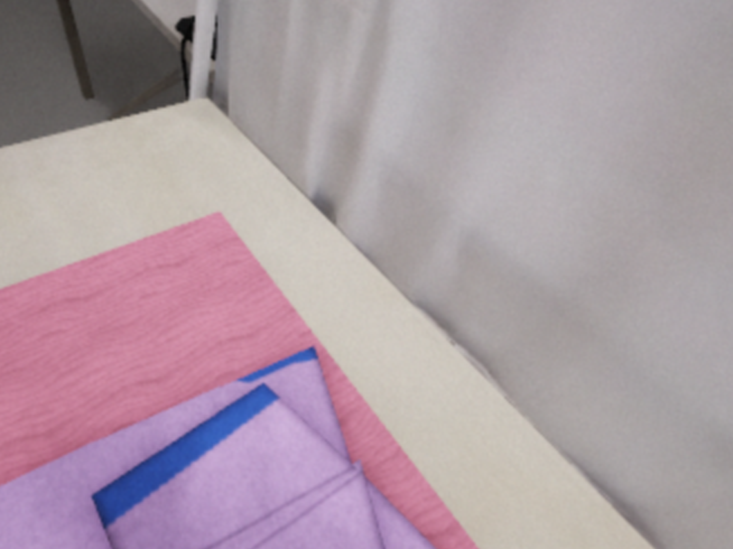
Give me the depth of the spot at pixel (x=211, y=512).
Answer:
~208 mm
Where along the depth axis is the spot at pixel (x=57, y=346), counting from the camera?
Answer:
~245 mm
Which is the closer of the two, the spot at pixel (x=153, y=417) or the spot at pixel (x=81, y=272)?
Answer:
the spot at pixel (x=153, y=417)
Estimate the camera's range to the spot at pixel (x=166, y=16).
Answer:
~743 mm
